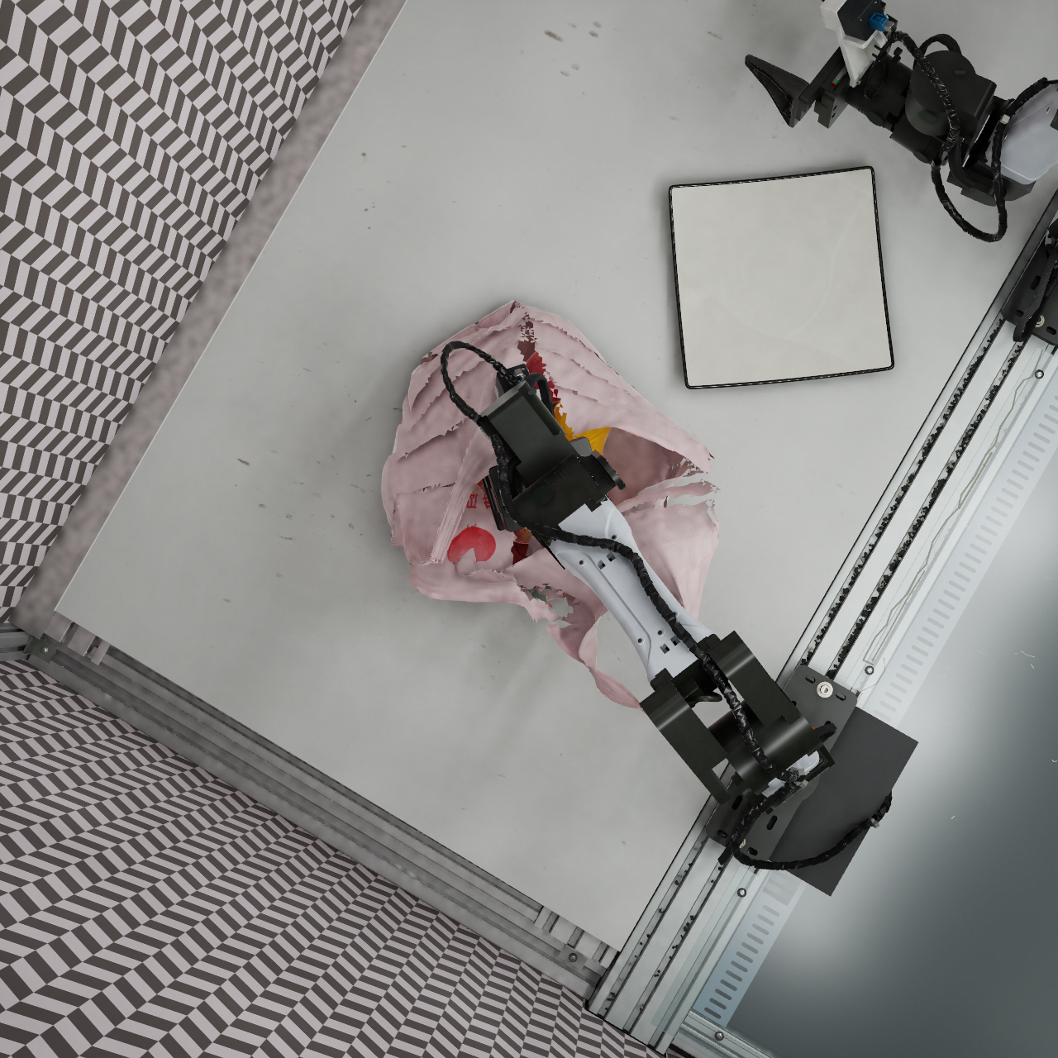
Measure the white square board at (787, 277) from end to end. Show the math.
Actual span ≈ 21.4 cm
Edge pixels: (675, 289), (883, 268)
Span in the image = √((883 − 675)² + (289 − 268)²) = 209 px
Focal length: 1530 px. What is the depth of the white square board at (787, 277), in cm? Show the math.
Depth = focal length × actual span / span in the image = 1530 × 21.4 / 209 = 156.7 cm
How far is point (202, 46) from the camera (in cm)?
135.5
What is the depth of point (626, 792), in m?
1.584
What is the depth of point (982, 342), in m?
1.584
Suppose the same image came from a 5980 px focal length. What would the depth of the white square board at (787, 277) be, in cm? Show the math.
Depth = focal length × actual span / span in the image = 5980 × 21.4 / 209 = 612.3 cm
